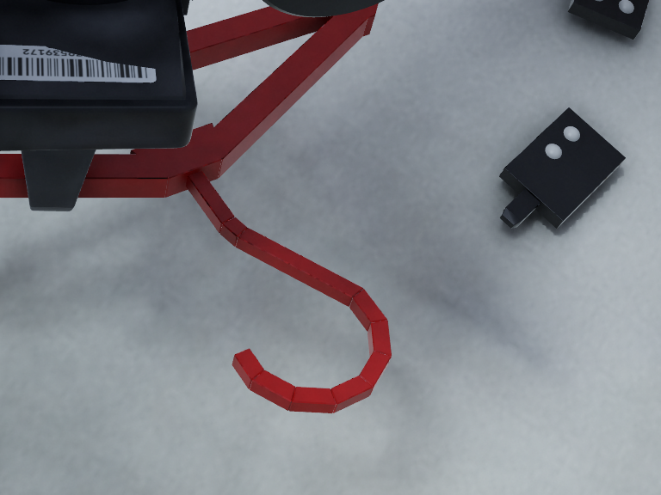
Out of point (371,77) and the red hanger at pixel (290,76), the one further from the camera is point (371,77).
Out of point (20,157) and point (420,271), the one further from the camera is point (420,271).
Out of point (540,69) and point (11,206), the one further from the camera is point (540,69).
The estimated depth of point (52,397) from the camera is 18.7 inches.
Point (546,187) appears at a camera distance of 21.2 inches.
